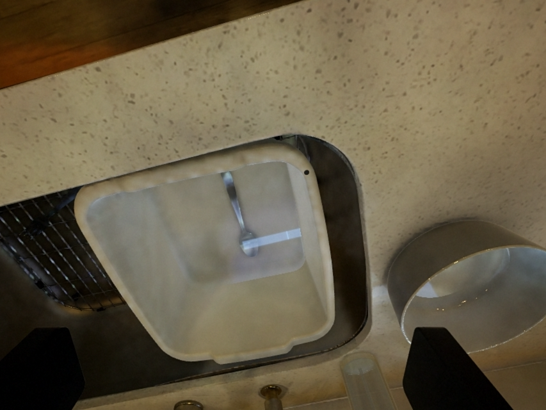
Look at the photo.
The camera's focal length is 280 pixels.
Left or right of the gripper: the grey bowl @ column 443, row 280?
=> I'm going with right.
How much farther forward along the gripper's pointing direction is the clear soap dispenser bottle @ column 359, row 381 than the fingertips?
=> 23.8 centimeters forward.
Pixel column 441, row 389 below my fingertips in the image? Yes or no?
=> Yes.
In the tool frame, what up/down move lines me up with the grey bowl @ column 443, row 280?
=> It's 16.4 centimeters down in the gripper's frame.
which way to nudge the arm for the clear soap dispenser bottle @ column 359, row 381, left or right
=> From what I can see, right.
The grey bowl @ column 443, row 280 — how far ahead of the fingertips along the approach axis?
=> I'd say 25.4 centimeters.
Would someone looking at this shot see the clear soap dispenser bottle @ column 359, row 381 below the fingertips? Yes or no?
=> Yes.
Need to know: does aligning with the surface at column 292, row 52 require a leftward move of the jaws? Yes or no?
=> no
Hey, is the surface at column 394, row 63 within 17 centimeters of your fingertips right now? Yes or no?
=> no
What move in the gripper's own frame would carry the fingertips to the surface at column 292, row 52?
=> It's 2.9 centimeters right, 10.4 centimeters up and 19.9 centimeters forward.
